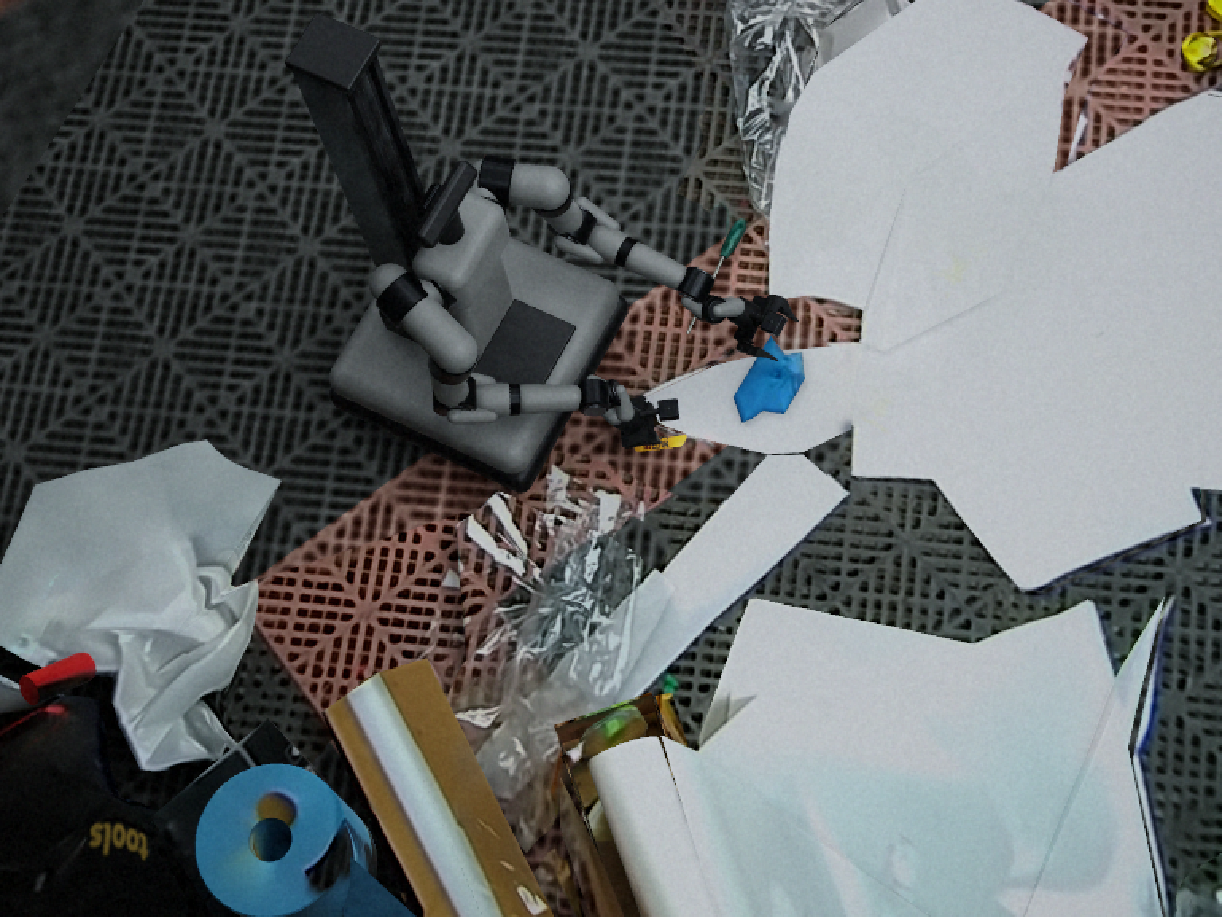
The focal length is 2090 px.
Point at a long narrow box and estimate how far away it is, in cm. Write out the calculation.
Pixel: (454, 841)
Opposite edges: (377, 837), (488, 783)
Size in the image = √((488 - 377)² + (837 - 783)²) = 123 px
Physical size ≈ 24.1 cm
Depth = focal length · physical size / size in the image = 2090 · 24.1 / 123 = 409.5 cm
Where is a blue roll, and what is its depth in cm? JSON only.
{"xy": [242, 857], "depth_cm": 376.2}
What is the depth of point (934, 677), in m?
4.217
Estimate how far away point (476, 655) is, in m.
4.287
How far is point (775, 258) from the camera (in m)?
4.595
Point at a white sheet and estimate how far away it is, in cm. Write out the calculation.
Pixel: (979, 104)
Opposite edges: (794, 107), (1035, 213)
Size in the image = √((1035 - 794)² + (213 - 107)²) = 263 px
Physical size ≈ 58.9 cm
Depth = focal length · physical size / size in the image = 2090 · 58.9 / 263 = 468.1 cm
